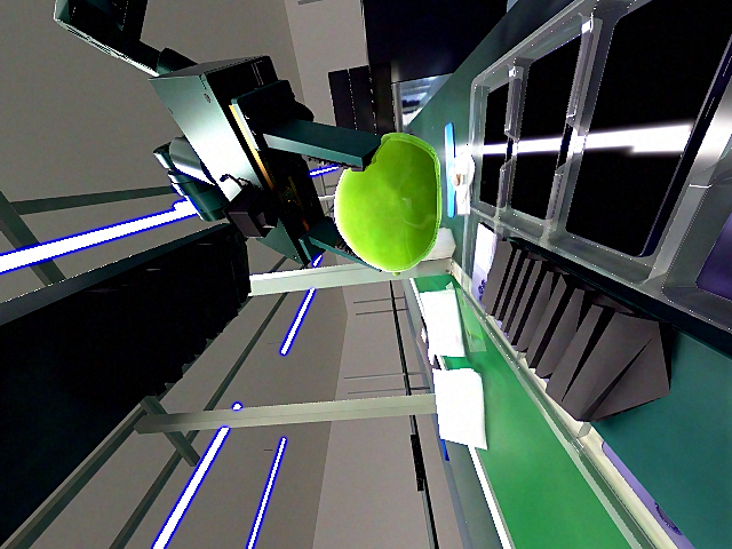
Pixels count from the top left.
the green utensil at 404,208 z-depth:
0.109m.
the phone at 639,185 to the blue strip at 450,140 dist:
0.488m.
depth to the spot at 607,96:
0.187m.
distance from camera to the blue strip at 450,140:
0.580m.
